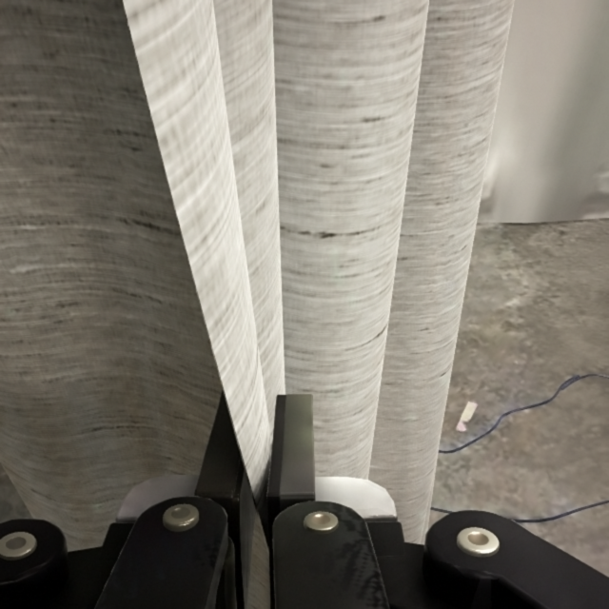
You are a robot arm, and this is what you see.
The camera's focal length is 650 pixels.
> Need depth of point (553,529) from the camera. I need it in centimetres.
149.4cm.
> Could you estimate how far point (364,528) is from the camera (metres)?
Depth: 0.083m.
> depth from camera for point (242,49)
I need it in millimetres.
The camera is 96mm from point (242,49).
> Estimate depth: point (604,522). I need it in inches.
It's 59.3in away.
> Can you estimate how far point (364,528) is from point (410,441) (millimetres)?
Around 436mm.
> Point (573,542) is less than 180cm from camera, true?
yes
